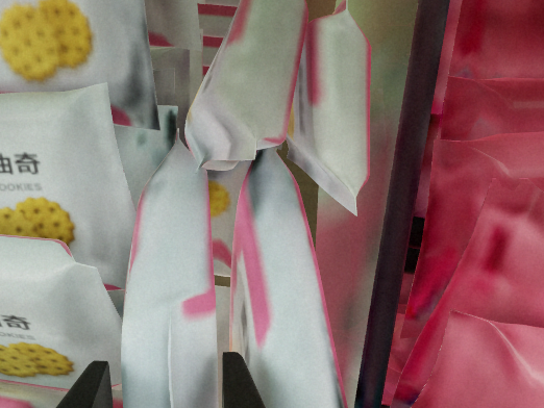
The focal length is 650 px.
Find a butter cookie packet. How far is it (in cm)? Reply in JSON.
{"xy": [169, 356], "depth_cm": 11.0}
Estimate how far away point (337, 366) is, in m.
0.114
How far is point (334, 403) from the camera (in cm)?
10.8
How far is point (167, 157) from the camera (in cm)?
16.2
